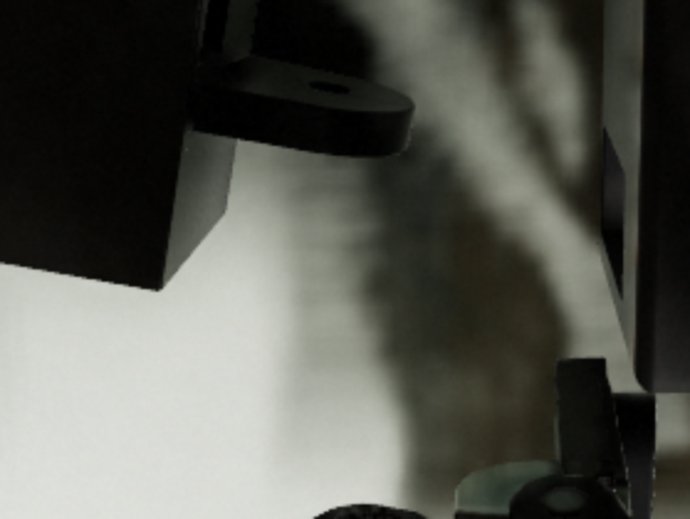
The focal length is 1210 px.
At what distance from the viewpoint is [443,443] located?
0.196 meters

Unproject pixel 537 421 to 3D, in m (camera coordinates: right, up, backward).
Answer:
(0.031, -0.026, -0.193)

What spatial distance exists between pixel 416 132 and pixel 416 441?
0.166 ft

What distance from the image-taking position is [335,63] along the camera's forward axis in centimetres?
17.9

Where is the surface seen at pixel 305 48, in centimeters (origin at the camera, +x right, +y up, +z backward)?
(-0.6, 3.1, -17.9)

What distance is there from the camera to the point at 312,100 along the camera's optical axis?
0.510 feet

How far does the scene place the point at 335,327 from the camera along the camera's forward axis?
7.55 inches

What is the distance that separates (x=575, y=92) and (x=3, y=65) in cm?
7.8

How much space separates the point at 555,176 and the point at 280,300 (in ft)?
0.153

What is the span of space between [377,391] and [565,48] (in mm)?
62

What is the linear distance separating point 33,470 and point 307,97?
86 mm

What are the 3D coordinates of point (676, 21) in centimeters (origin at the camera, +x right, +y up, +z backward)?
(3.5, 2.6, -12.6)

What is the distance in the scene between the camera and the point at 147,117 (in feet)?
0.486

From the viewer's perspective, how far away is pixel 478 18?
6.87 inches

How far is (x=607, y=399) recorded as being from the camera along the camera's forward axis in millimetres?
147

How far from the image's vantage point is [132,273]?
154 mm

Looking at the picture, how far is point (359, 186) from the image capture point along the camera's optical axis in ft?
0.605
